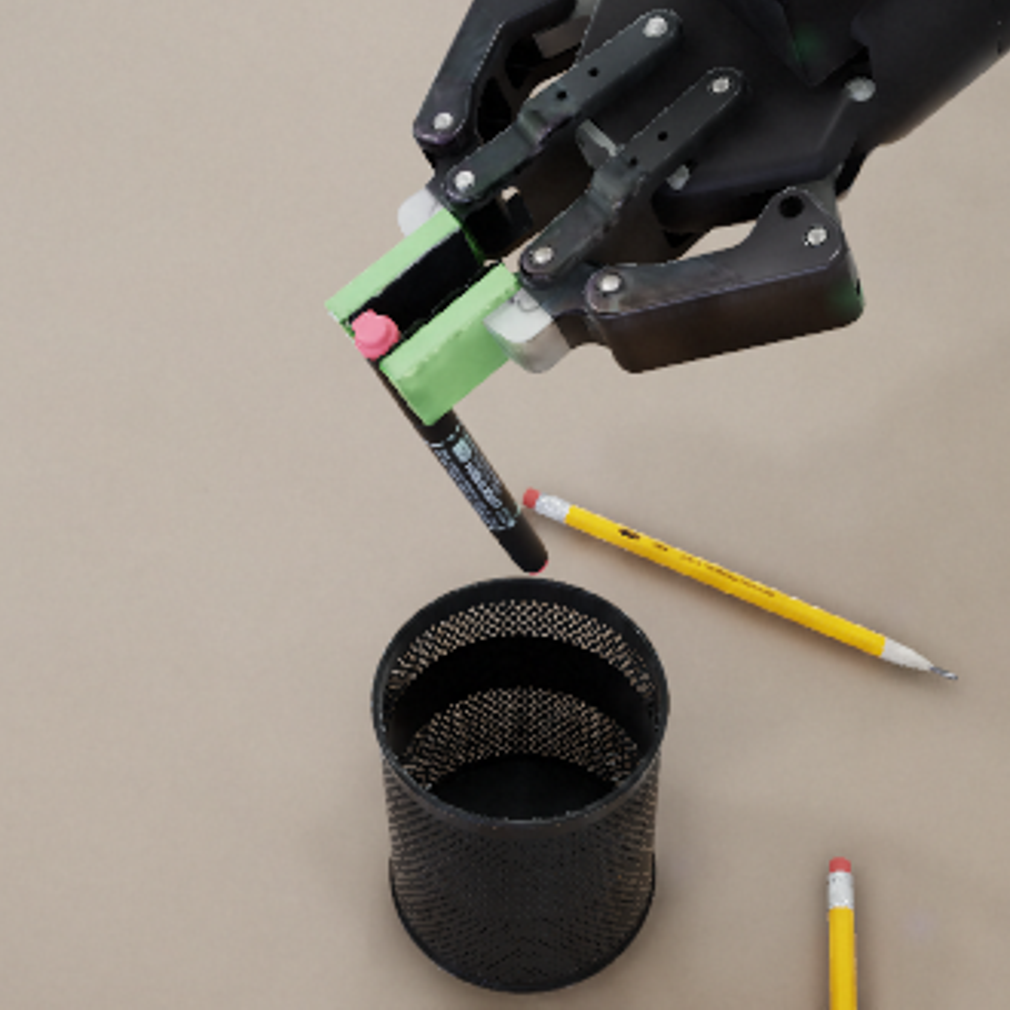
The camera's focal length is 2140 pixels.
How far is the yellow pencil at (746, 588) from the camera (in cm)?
73.6
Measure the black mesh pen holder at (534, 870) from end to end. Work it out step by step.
True size ~ 12.8 cm
Endpoints: (520, 575), (520, 994)
Apparent size = 994 - 575 = 419 px
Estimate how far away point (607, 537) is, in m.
0.75
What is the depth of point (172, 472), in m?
0.78
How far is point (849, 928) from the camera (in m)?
0.65
